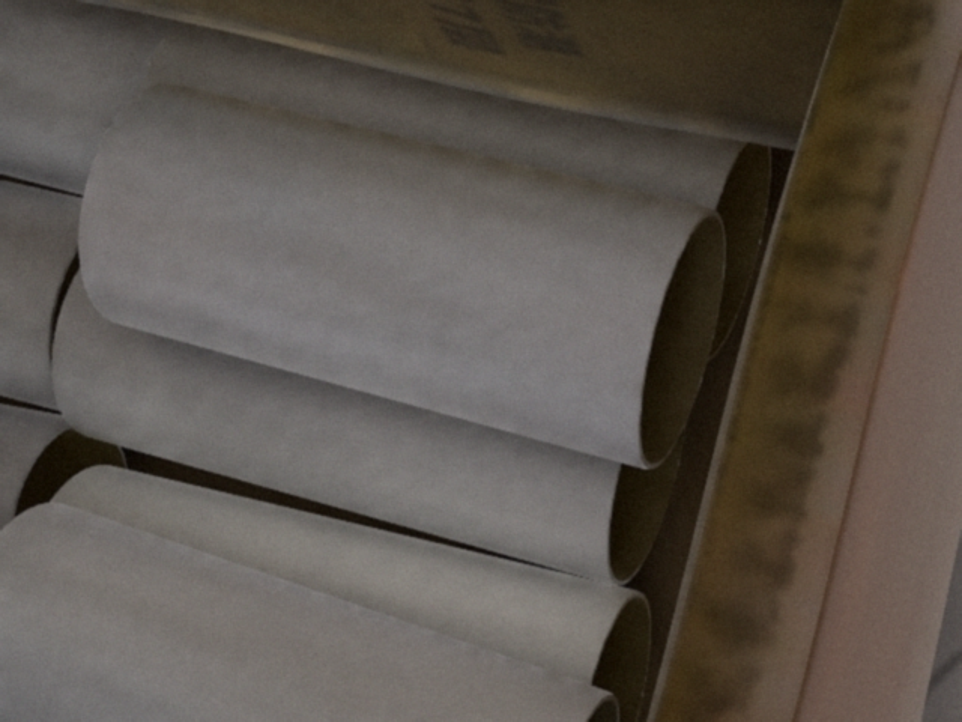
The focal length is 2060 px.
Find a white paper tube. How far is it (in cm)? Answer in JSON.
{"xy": [359, 226], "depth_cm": 32.7}
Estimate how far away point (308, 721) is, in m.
0.315
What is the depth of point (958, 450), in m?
0.298
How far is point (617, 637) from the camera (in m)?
0.390
